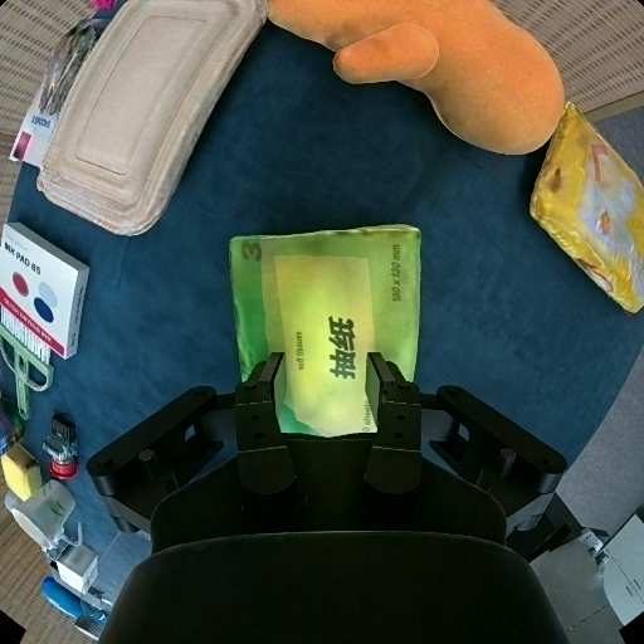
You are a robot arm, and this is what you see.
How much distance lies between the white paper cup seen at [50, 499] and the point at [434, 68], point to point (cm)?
Roughly 58.9 centimetres.
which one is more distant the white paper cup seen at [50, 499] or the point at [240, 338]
The white paper cup seen at [50, 499].
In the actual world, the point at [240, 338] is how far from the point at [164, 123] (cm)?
Roughly 13.8 centimetres.
